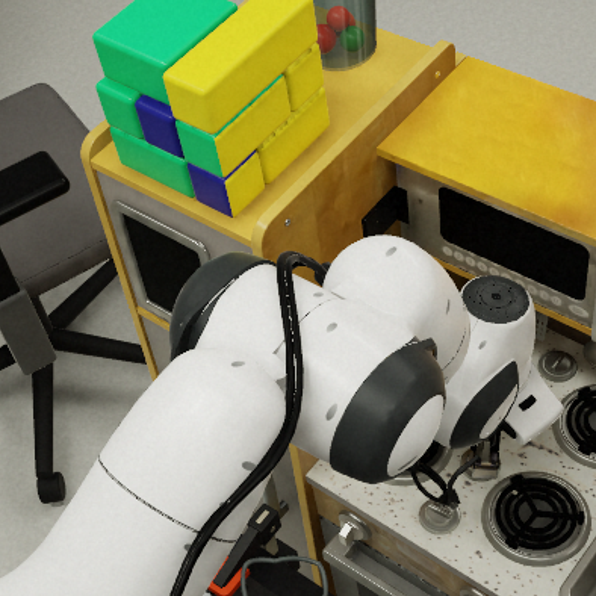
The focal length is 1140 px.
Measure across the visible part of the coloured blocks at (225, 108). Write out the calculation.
Real span ~ 24.0 cm
Endpoints: (103, 108), (327, 108)
Span in pixels = 327 - 103 = 224 px
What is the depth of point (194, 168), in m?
1.18
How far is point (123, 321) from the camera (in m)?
2.50
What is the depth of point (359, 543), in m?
1.56
